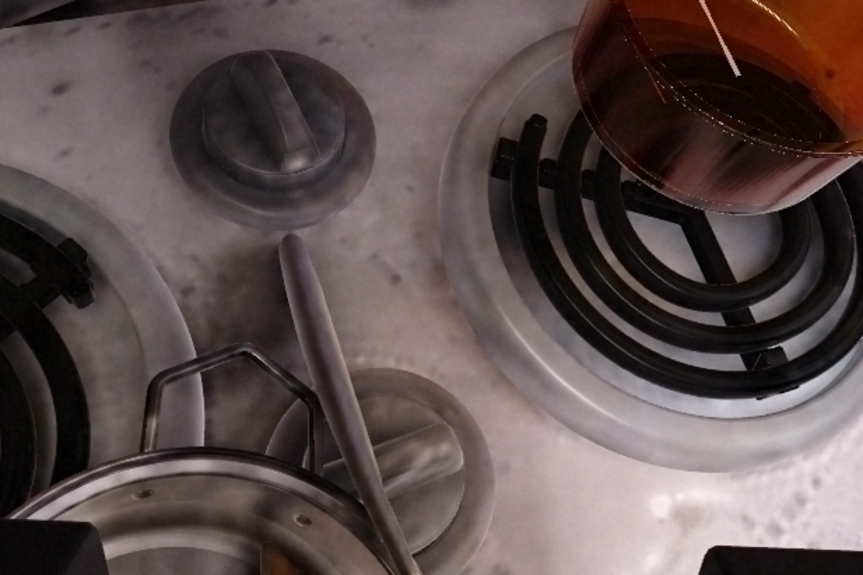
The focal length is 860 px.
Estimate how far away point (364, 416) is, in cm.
19.4
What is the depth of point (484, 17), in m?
0.26
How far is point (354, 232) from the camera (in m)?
0.22
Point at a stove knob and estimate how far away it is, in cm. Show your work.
Location: (277, 123)
Edge pixels: (205, 99), (342, 149)
Size in pixels = √((342 − 205)² + (149 − 99)²) = 146 px
Actual size ≈ 3.7 cm
Distance = focal length × actual size / size in pixels = 860 × 3.7 / 146 = 21.8 cm
